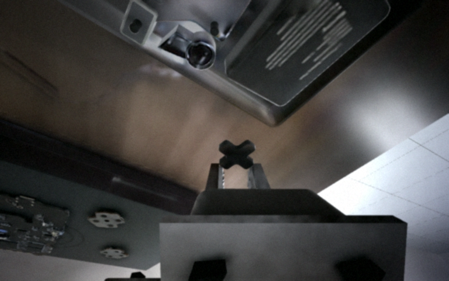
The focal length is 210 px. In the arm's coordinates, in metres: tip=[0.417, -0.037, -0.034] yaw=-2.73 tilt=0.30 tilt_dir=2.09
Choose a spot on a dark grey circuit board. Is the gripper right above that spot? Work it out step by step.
Dark grey circuit board: pixel (22, 234)
Spot straight below the gripper: (231, 128)
Gap right in the picture ≈ -0.178 m
Gap up in the picture ≈ -0.084 m
Picture right, in the arm's axes = (cos(yaw), sin(yaw)) = (cos(-2.73), sin(-2.73)) = (-0.916, -0.400)
Picture up, in the arm's axes = (-sin(yaw), cos(yaw)) = (0.400, -0.916)
Move = gap right * picture right + gap up * picture up = -0.178 * (-0.916, -0.400) + (-0.084) * (0.400, -0.916) = (0.129, 0.148) m
Goal = tip + move = (0.417, -0.037) + (0.129, 0.148) = (0.546, 0.111) m
Length of the move = sqrt(0.129^2 + 0.148^2) = 0.196 m
Lined up (within 0.02 m)? 0.196 >= 0.02, so no
